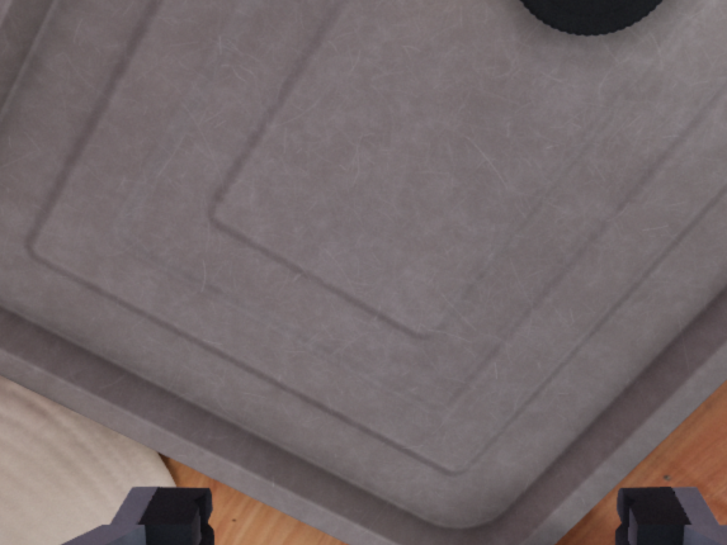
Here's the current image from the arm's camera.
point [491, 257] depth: 32.1 cm.
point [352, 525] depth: 37.5 cm.
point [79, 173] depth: 31.7 cm.
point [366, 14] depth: 28.3 cm.
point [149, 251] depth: 33.1 cm.
